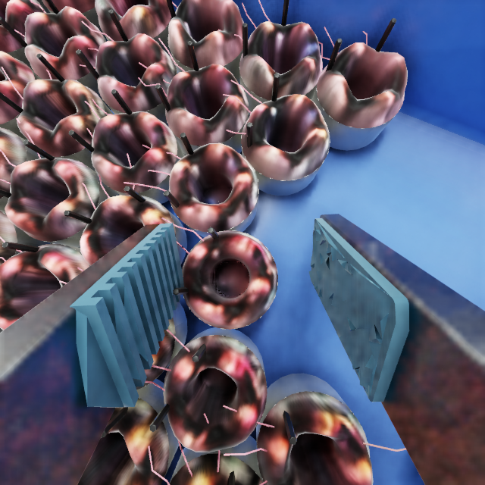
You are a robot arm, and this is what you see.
<question>Determine the axial distance between the fingertips and the copper coil @ (239, 286).</question>
<answer>14 millimeters</answer>
<question>Determine the axial distance between the fingertips and the spot at pixel (397, 197).
A) 18 millimeters
B) 39 millimeters</question>
<answer>B</answer>
<question>Determine the axial distance between the fingertips and the spot at pixel (148, 10).
A) 62 millimeters
B) 95 millimeters
C) 146 millimeters
D) 41 millimeters</question>
<answer>A</answer>
<question>Determine the axial distance between the fingertips and the spot at pixel (467, 70).
A) 41 millimeters
B) 5 millimeters
C) 10 millimeters
D) 20 millimeters</question>
<answer>A</answer>
<question>The spot at pixel (467, 70), left or right of the fingertips, and how much?
A) left 87 millimeters
B) right 87 millimeters</question>
<answer>B</answer>
